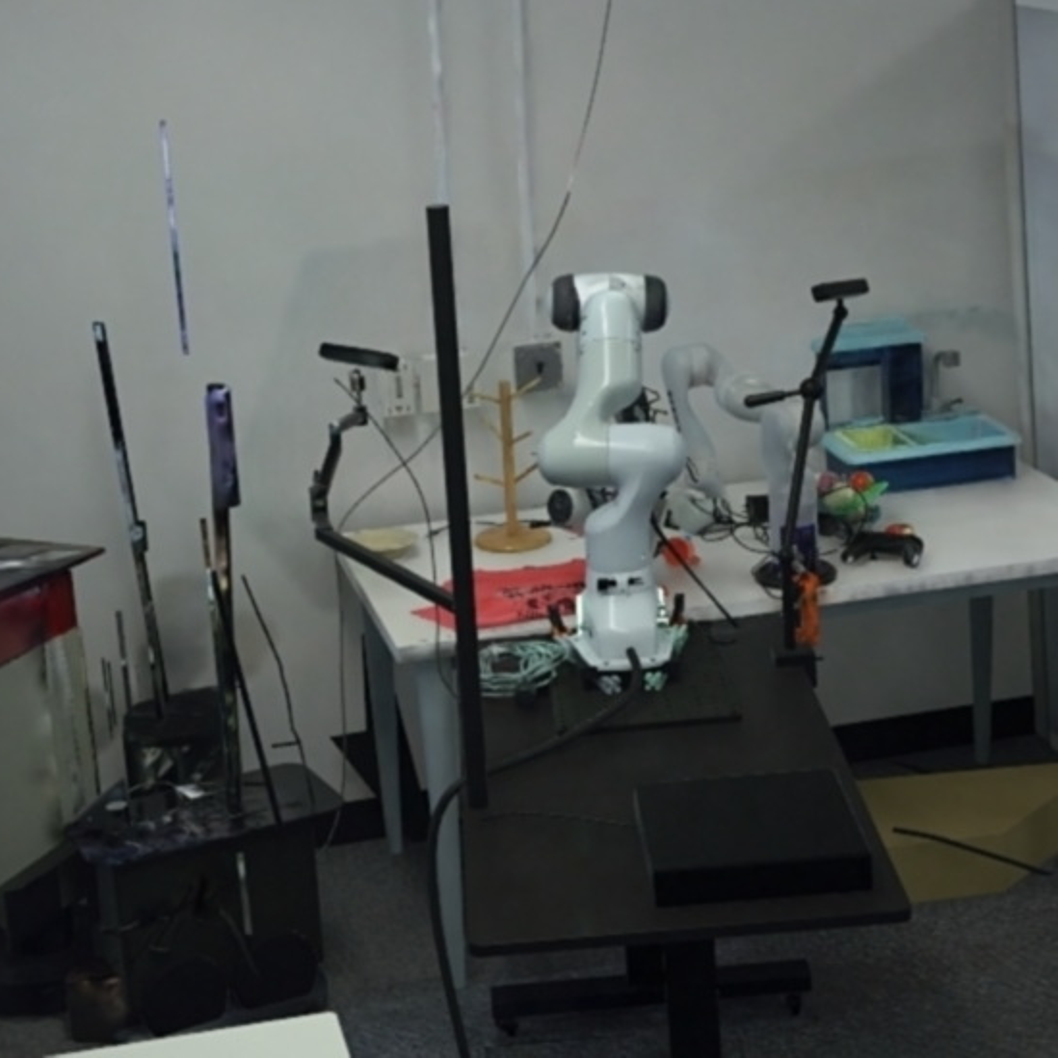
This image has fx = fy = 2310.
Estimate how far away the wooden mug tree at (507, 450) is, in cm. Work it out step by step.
Physical size ≈ 35.9 cm
Edge pixels: (503, 380), (513, 552)
Size in pixels = √((513 − 503)² + (552 − 380)²) = 172 px
Depth = focal length × physical size ÷ size in pixels = 2310 × 35.9 ÷ 172 = 482.1 cm
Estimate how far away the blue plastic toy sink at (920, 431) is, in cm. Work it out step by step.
Physical size ≈ 37.2 cm
Edge pixels: (908, 327), (927, 489)
Size in pixels = √((927 − 908)² + (489 − 327)²) = 163 px
Depth = focal length × physical size ÷ size in pixels = 2310 × 37.2 ÷ 163 = 527.2 cm
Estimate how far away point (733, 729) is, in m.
3.753
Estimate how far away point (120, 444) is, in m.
4.651
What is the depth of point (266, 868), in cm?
440.7
